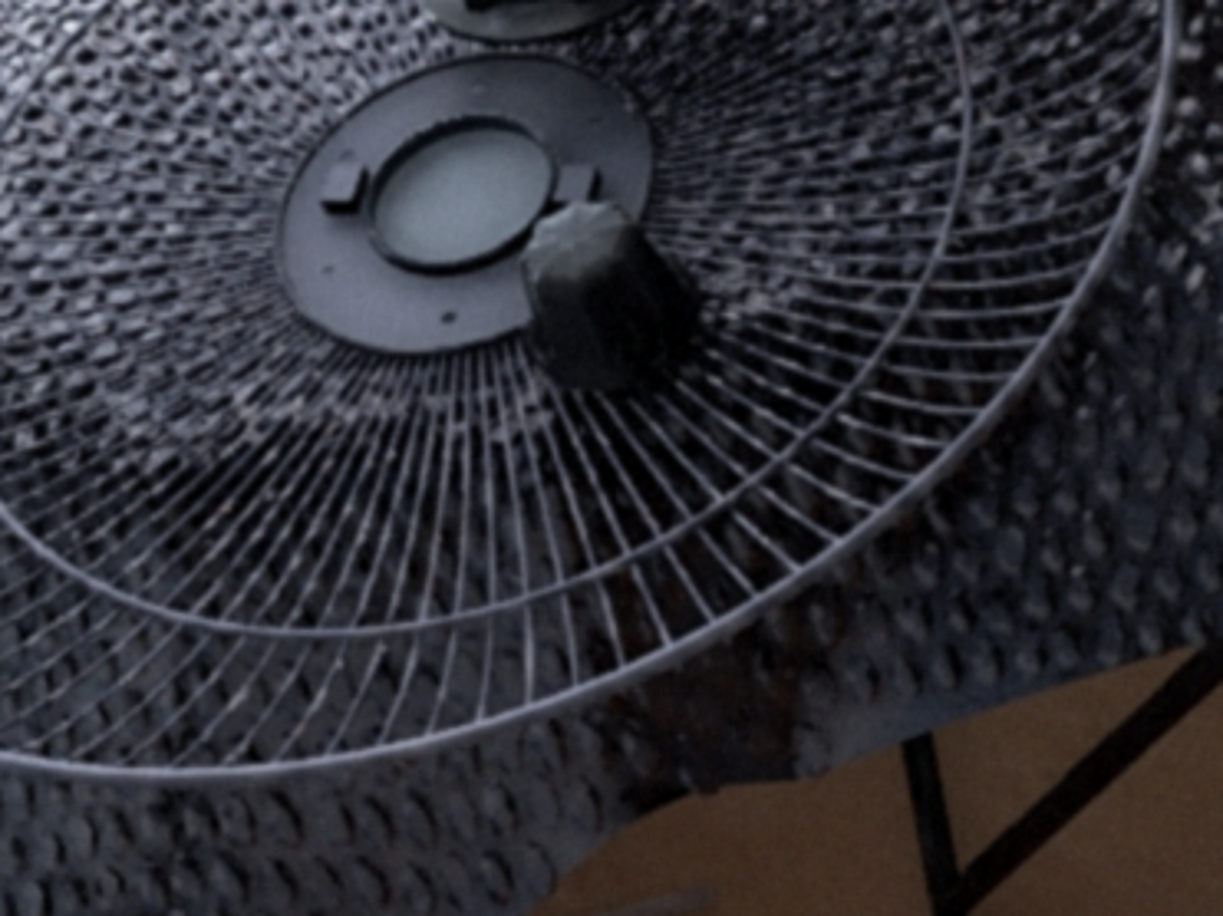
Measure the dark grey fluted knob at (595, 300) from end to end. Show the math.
Real size ≈ 4.8 cm
Edge pixels: (532, 237), (662, 367)
Apparent size = √((662 - 532)² + (367 - 237)²) = 184 px
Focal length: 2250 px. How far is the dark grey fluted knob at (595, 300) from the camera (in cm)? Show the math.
Distance from the camera = focal length · real size / apparent size = 2250 · 4.8 / 184 = 58.7 cm
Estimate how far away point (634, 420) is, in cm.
61.7
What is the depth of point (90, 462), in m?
0.606
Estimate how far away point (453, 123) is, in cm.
67.1
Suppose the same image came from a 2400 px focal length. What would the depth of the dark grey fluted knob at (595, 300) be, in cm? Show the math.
Distance from the camera = focal length · real size / apparent size = 2400 · 4.8 / 184 = 62.6 cm
